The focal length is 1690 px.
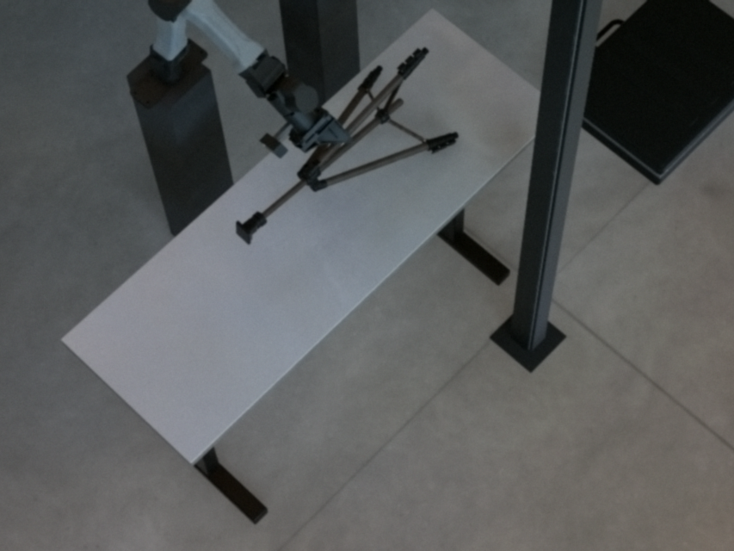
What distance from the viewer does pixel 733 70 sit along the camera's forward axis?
15.482ft

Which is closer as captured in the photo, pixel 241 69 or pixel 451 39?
pixel 241 69

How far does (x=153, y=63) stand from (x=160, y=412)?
2.632 ft

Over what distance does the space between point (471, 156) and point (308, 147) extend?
43.6cm

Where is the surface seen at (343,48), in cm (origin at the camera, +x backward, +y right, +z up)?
(-446.1, -6.1, 59.8)

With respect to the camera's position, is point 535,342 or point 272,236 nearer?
point 272,236

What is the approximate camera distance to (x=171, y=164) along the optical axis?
13.761ft

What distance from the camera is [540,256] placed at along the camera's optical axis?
13.046 feet

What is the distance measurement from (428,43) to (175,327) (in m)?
0.930

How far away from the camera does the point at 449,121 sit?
3945 millimetres

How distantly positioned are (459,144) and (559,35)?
766 mm

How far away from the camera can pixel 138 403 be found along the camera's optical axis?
12.003 feet

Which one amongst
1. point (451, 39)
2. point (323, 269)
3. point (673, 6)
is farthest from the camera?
point (673, 6)

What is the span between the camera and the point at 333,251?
3.805m

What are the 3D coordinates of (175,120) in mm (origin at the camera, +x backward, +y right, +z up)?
(-3959, -449, 361)

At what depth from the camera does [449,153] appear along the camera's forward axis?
3908 mm

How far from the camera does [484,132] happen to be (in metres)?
3.930

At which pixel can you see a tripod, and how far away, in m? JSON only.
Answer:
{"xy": [321, 158], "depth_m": 3.706}
